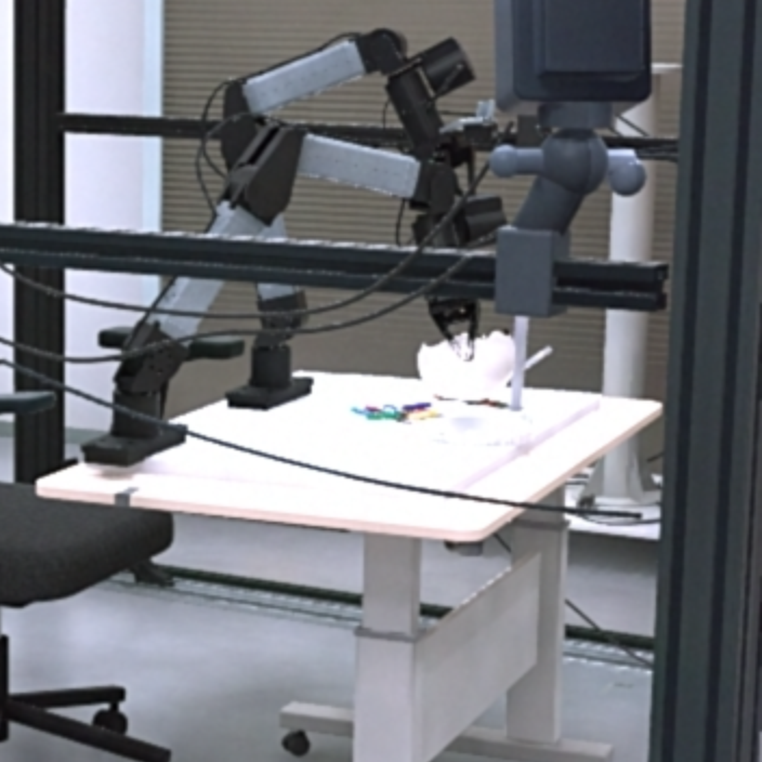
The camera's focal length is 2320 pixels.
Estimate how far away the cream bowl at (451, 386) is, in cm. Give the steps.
Real span ≈ 13.0 cm
Edges: (420, 374), (514, 361)
Apparent span = √((514 - 420)² + (374 - 361)²) = 95 px
Depth = focal length · real span / apparent span = 2320 · 13.0 / 95 = 317.5 cm
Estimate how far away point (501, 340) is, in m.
3.167
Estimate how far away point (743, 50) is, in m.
1.918
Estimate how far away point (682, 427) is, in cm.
200.0
